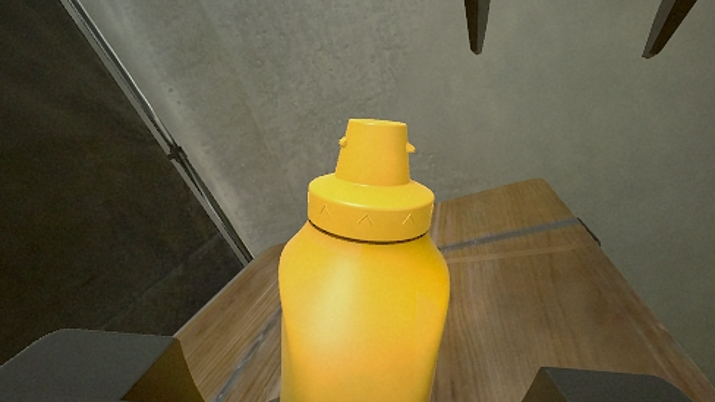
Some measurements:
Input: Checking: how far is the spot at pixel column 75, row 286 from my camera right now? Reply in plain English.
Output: The spot at pixel column 75, row 286 appears at a camera distance of 54.0 cm.
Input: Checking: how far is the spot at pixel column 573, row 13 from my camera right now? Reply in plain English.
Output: The spot at pixel column 573, row 13 appears at a camera distance of 55.0 cm.
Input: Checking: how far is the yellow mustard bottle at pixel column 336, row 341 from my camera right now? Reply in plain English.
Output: The yellow mustard bottle at pixel column 336, row 341 appears at a camera distance of 7.9 cm.
